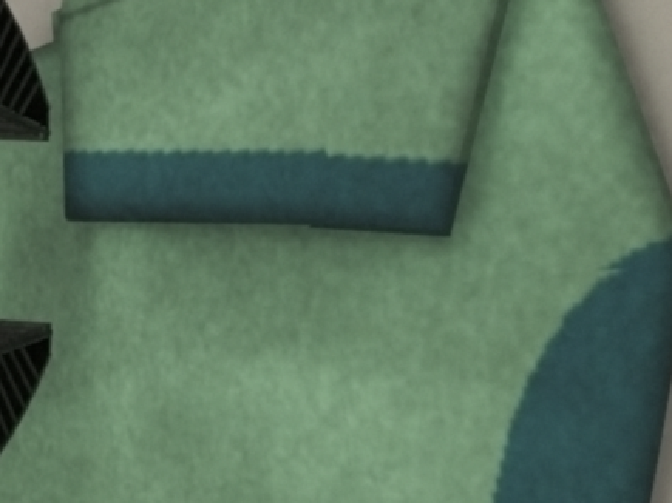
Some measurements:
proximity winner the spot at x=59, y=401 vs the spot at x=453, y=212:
the spot at x=453, y=212
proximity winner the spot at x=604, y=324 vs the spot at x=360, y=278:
the spot at x=604, y=324
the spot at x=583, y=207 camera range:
159 millimetres
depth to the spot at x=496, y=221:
167 millimetres
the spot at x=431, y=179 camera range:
168 millimetres
